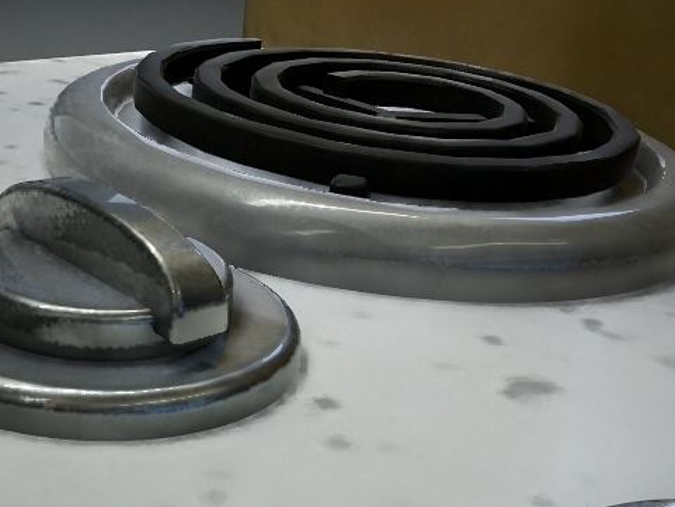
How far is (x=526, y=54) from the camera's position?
32.1 cm

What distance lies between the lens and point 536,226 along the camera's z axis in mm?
202

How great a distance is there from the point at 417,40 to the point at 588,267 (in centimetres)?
15.1

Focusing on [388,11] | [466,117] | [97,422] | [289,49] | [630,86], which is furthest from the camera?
[388,11]

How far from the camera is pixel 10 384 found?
0.466 feet

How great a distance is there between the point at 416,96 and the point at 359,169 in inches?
2.74

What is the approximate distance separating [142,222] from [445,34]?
19.6 centimetres

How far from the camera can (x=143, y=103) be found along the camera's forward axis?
0.234 metres

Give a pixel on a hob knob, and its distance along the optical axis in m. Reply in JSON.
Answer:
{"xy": [34, 273], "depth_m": 0.156}

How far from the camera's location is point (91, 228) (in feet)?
0.517

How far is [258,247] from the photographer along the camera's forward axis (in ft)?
0.649

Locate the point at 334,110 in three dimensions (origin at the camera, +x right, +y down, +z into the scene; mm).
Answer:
(0, -27, 232)

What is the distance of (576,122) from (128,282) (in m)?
0.125

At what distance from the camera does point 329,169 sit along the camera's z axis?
208mm

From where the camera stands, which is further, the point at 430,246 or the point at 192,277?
the point at 430,246

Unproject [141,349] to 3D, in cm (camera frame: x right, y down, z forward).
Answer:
(-2.4, 1.1, 15.0)

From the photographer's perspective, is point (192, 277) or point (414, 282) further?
point (414, 282)

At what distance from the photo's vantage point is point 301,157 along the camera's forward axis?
209mm
